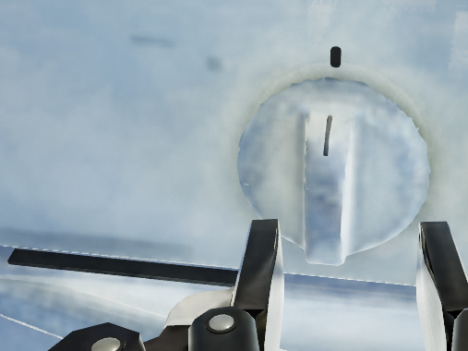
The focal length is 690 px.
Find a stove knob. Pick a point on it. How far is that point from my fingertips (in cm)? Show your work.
Where the fingertips would meet: at (350, 255), depth ≈ 16.4 cm
Stove knob: at (362, 172), depth ≈ 19.7 cm
Forward = object depth - fingertip depth = 19.7 - 16.4 = 3.3 cm
Right of the fingertips ≈ 0.4 cm
Down from the fingertips ≈ -2.2 cm
Straight-line distance = √(forward² + right² + down²) = √(3.3² + 0.4² + (-2.2)²) = 4.0 cm
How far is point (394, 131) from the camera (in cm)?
19.0
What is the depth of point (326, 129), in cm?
18.1
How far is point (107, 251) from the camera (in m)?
0.24
